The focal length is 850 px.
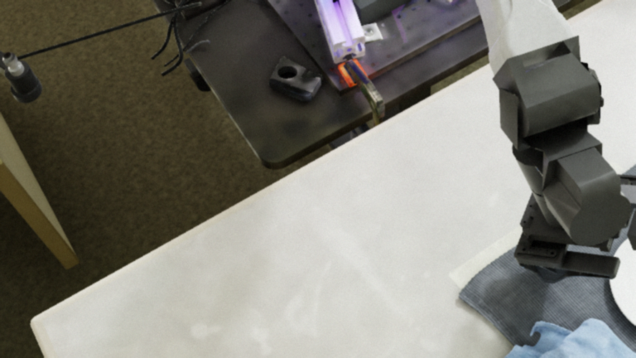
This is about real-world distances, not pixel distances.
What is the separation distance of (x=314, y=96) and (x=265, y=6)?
0.182m

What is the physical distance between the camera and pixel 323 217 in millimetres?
1031

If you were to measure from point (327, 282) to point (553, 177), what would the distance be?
33.5 centimetres

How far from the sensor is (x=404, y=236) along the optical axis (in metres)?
1.007

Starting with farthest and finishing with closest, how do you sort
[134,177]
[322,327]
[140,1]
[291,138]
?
[140,1] → [134,177] → [291,138] → [322,327]

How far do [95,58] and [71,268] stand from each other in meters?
0.592

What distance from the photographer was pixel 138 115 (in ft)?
6.827

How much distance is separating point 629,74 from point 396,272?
16.03 inches

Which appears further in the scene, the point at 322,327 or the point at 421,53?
the point at 421,53

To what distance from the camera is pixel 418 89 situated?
115.2cm

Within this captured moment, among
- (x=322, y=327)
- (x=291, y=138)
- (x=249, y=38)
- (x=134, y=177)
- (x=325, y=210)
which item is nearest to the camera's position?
(x=322, y=327)

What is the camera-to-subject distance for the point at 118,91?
6.974 ft

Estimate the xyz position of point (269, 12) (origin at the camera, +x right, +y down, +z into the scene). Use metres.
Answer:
(-0.070, -0.242, 1.236)

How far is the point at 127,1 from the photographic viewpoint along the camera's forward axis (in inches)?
89.78

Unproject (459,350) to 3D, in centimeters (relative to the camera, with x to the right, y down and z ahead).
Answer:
(15.4, 18.8, 93.0)

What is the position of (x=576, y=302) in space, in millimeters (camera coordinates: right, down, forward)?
(286, 136, 942)

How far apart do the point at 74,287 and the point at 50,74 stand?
0.612m

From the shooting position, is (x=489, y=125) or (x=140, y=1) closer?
(x=489, y=125)

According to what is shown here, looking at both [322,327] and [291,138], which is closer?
[322,327]

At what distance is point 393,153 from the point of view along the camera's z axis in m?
1.067

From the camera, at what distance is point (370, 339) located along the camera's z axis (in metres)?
0.946

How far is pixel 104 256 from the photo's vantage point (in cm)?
189.0

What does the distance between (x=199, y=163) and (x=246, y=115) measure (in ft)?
2.845
